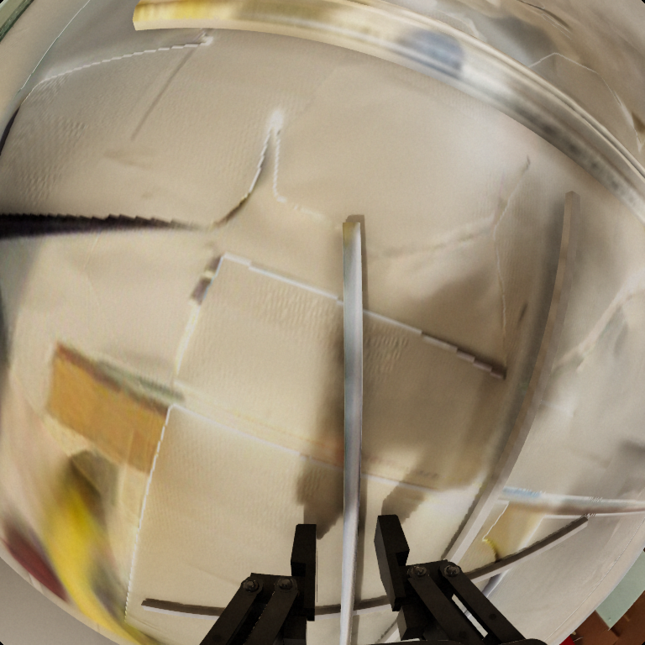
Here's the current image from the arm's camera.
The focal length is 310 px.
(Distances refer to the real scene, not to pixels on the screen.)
Operator: Tell me the distance between the spot at pixel (383, 569) and the spot at pixel (313, 557).
Robot: About 2.3 cm
Operator: Give me the range from the camera to the spot at pixel (471, 531).
Robot: About 9.3 cm
Operator: For this image, determine the depth of the spot at pixel (445, 25).
Robot: About 8.3 cm
Operator: How far is the spot at pixel (471, 531) to the spot at pixel (445, 25)?
Robot: About 20.9 cm
Operator: Estimate the camera's range to the spot at pixel (383, 569).
Robot: About 7.8 cm
Operator: From the camera, how far is the spot at pixel (313, 557)?
Robot: About 8.1 cm
